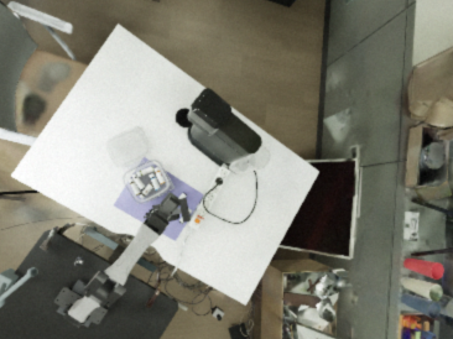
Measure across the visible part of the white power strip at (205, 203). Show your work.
Real size ≈ 35.3 cm
Opposite edges: (189, 233), (225, 168)
Apparent size = √((225 − 189)² + (233 − 168)²) = 74 px
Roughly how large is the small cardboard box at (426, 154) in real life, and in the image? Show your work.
Real size ≈ 39.9 cm
Opposite edges: (425, 126), (429, 201)
Apparent size = √((429 − 425)² + (201 − 126)²) = 75 px
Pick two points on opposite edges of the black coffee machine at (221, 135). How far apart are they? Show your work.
Real size ≈ 28.4 cm
Opposite edges: (191, 105), (243, 157)
Apparent size = √((243 − 191)² + (157 − 105)²) = 74 px
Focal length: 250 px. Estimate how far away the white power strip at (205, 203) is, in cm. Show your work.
Distance from the camera = focal length × real size / apparent size = 250 × 35.3 / 74 = 119.3 cm
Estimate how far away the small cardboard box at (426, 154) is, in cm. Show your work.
Distance from the camera = focal length × real size / apparent size = 250 × 39.9 / 75 = 133.0 cm
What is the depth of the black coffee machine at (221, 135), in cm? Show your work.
Distance from the camera = focal length × real size / apparent size = 250 × 28.4 / 74 = 95.9 cm
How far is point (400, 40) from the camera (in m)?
1.449
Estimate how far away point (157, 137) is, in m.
1.130
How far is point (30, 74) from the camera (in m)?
1.252
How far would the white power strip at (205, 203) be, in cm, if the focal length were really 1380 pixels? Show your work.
Distance from the camera = focal length × real size / apparent size = 1380 × 35.3 / 74 = 658.3 cm
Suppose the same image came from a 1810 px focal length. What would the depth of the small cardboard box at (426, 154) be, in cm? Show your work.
Distance from the camera = focal length × real size / apparent size = 1810 × 39.9 / 75 = 962.9 cm
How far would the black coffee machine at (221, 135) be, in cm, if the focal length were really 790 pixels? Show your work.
Distance from the camera = focal length × real size / apparent size = 790 × 28.4 / 74 = 303.2 cm
